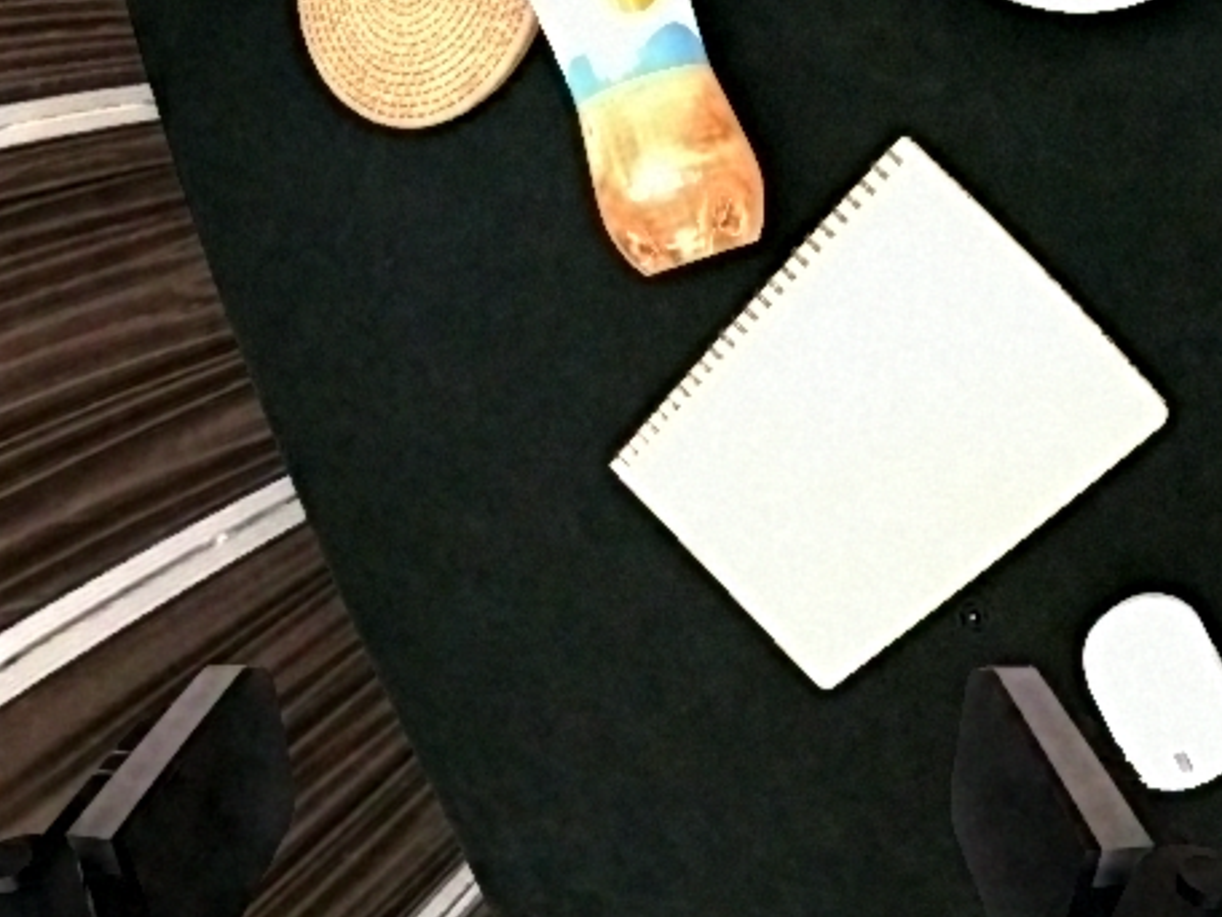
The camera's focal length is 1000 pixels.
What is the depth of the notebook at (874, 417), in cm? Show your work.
Physical size ≈ 15.6 cm
Endpoints: (755, 292), (1004, 554)
Size in pixels = √((1004 - 755)² + (554 - 292)²) = 361 px
Distance = focal length · physical size / size in pixels = 1000 · 15.6 / 361 = 43.2 cm
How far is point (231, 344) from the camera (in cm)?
111.0
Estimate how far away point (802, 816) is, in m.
0.547
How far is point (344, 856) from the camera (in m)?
1.097
